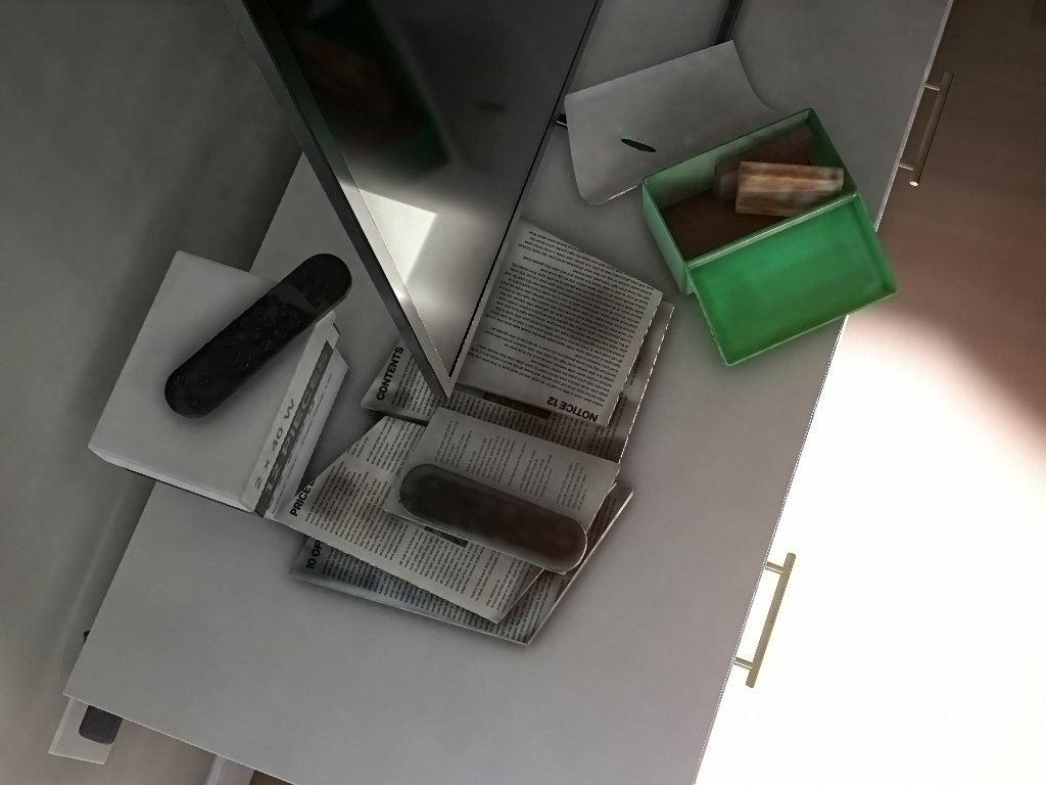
the remote control @ (200,397) z distance from camera:
1001 mm
the remote control @ (200,397) / the green box @ (759,290) distance:
411 mm
the remote control @ (200,397) width (real):
39 mm
